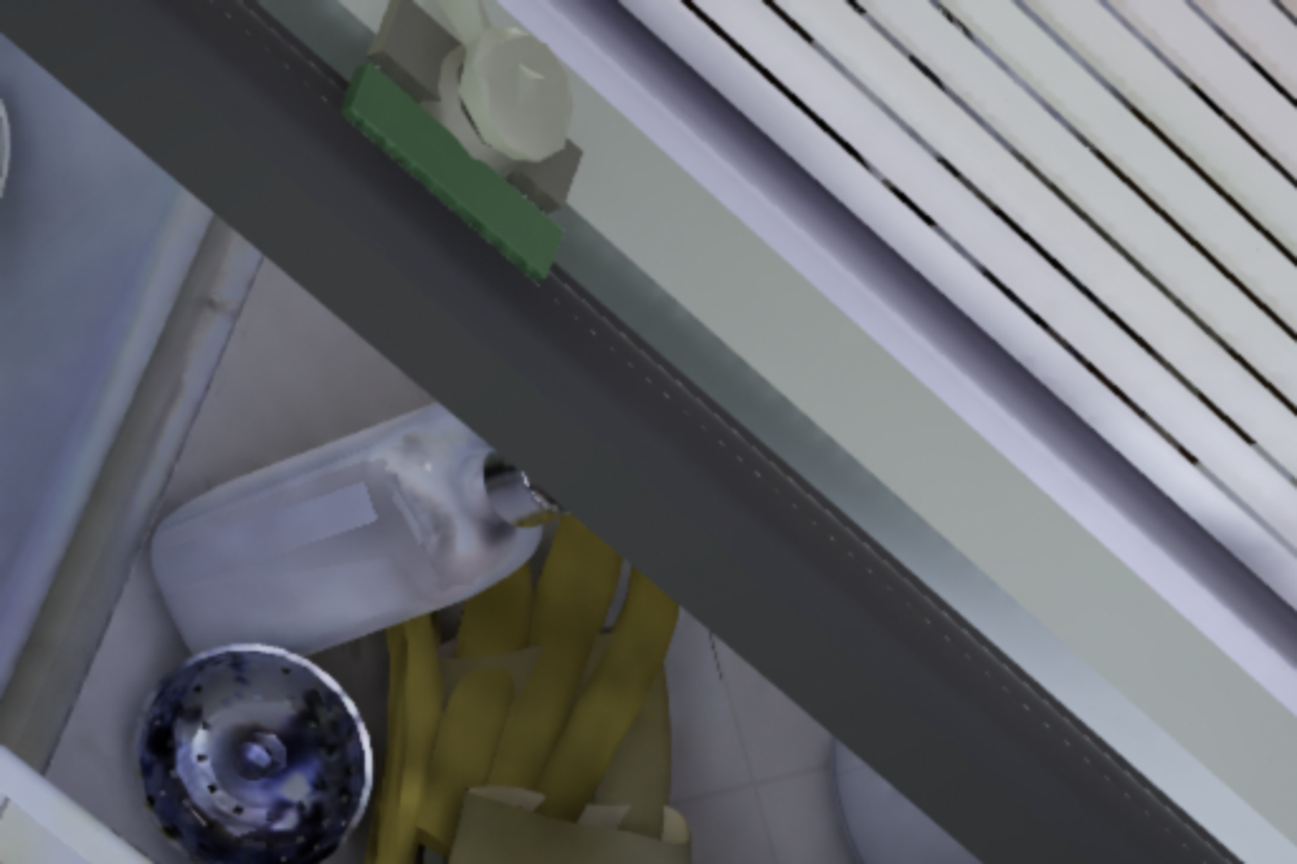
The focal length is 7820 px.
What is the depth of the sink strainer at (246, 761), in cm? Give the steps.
Actual size ~ 8.2 cm
Endpoints: (131, 761), (372, 761)
Apparent size = 372 - 131 = 241 px
Depth = focal length * actual size / apparent size = 7820 * 8.2 / 241 = 266.1 cm
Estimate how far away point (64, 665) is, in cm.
265.0
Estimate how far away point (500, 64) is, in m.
1.79
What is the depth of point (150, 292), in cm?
274.1
